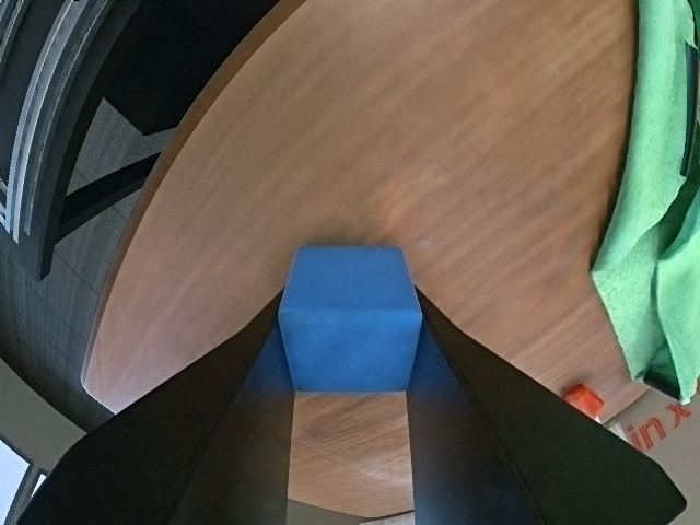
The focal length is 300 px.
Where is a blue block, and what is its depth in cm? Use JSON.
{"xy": [329, 315], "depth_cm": 6.1}
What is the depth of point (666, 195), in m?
0.062
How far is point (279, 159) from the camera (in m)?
0.075
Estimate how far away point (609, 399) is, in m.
0.148
